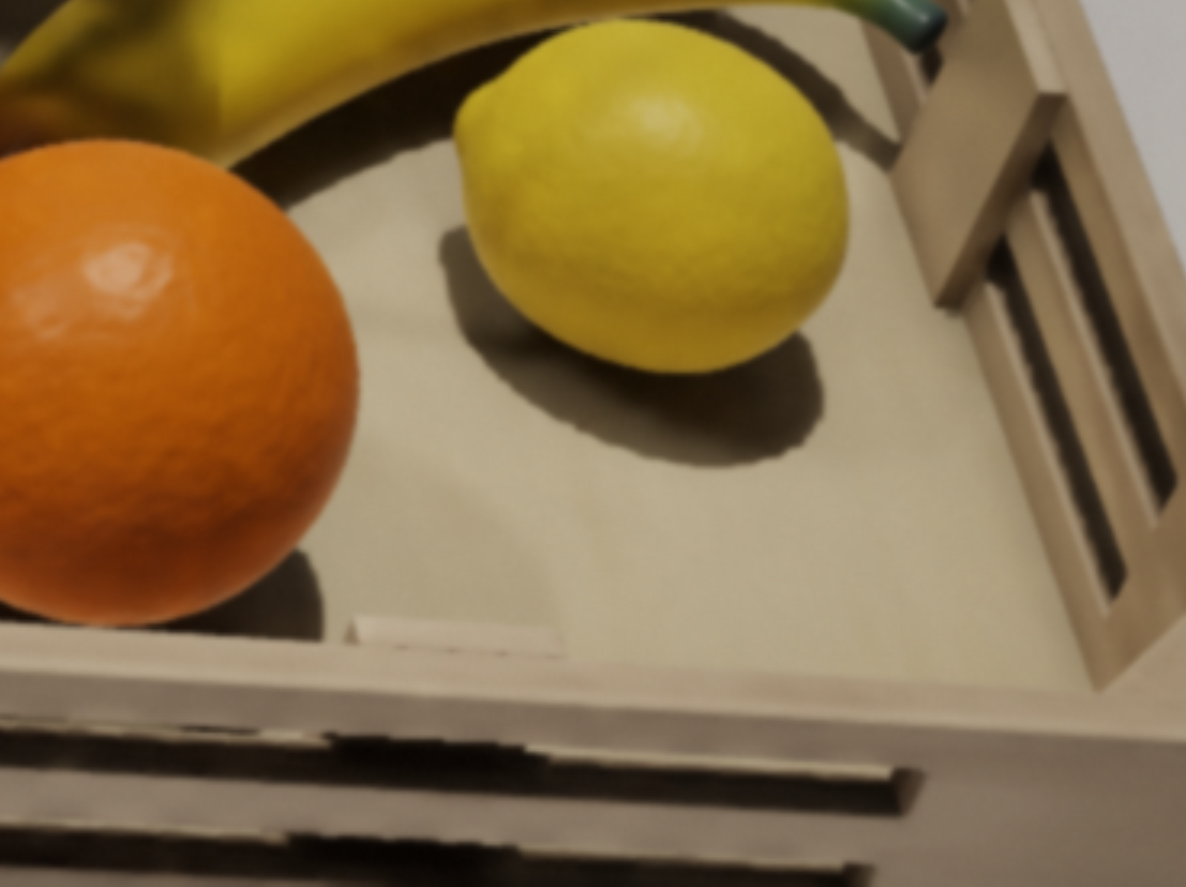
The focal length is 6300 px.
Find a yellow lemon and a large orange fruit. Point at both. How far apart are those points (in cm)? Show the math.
Yellow lemon: at (715, 216), depth: about 95.5 cm
Large orange fruit: at (104, 457), depth: about 87.1 cm
Gap in the image plane: about 9.6 cm
Depth gap = 95.5 - 87.1 = 8.4 cm
Distance = sqrt(gap in the image plane^2 + depth gap^2) = sqrt(9.6^2 + 8.4^2) = 12.8 cm
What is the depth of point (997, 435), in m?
1.006
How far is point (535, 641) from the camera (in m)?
0.870
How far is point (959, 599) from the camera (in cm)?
97.5
